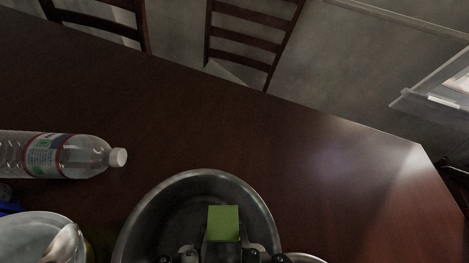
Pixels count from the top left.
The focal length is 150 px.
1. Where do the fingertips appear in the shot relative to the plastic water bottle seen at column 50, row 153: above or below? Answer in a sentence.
The fingertips appear below the plastic water bottle seen at column 50, row 153 in the shot.
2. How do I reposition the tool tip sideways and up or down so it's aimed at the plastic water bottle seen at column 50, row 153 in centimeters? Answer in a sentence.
Getting the TCP in line with the plastic water bottle seen at column 50, row 153 takes 21.4 centimeters left and 8.0 centimeters up.
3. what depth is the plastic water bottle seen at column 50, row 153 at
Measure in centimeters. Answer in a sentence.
From the viewpoint of this photo, the plastic water bottle seen at column 50, row 153 is 18.8 centimeters away.
